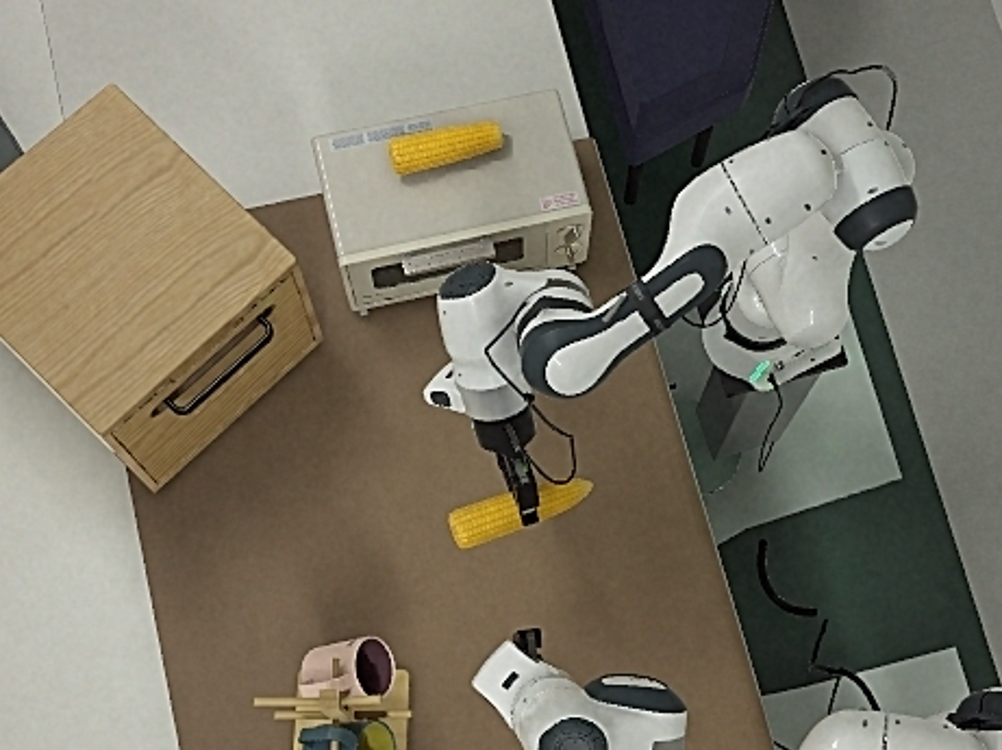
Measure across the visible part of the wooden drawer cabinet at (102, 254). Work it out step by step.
Real size ≈ 46.2 cm
Endpoints: (12, 163), (252, 404)
Apparent size = √((252 - 12)² + (404 - 163)²) = 340 px
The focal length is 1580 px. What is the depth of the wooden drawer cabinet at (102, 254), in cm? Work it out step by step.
Depth = focal length · real size / apparent size = 1580 · 46.2 / 340 = 214.7 cm
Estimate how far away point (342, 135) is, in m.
2.22
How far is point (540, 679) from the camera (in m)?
1.74
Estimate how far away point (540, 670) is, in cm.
174.5
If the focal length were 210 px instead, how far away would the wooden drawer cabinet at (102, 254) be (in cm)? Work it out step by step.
Depth = focal length · real size / apparent size = 210 · 46.2 / 340 = 28.5 cm
